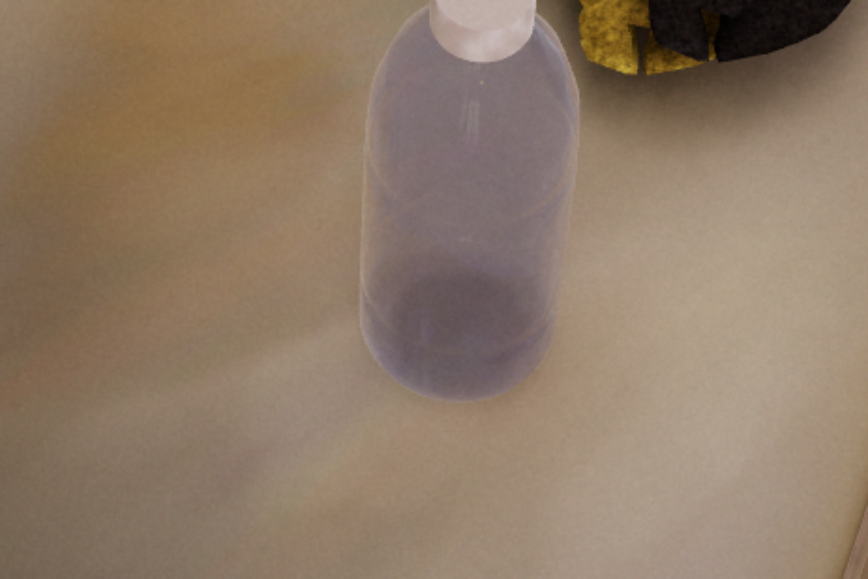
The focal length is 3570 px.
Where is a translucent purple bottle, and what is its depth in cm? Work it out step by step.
Location: (492, 274)
Edge pixels: (361, 197), (571, 212)
Size in the image = √((571 − 361)² + (212 − 197)²) = 211 px
Physical size ≈ 6.3 cm
Distance from the camera = focal length × physical size / size in the image = 3570 × 6.3 / 211 = 106.6 cm
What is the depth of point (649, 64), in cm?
120.1
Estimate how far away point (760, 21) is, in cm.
120.1
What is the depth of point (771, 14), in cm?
120.3
